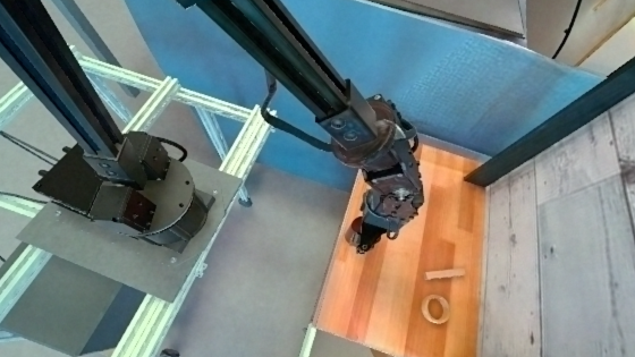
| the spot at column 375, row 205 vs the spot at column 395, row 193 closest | the spot at column 395, row 193 |
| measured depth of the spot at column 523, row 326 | 32.1 centimetres |
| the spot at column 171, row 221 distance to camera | 29.0 centimetres |
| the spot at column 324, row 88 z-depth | 14.2 centimetres |
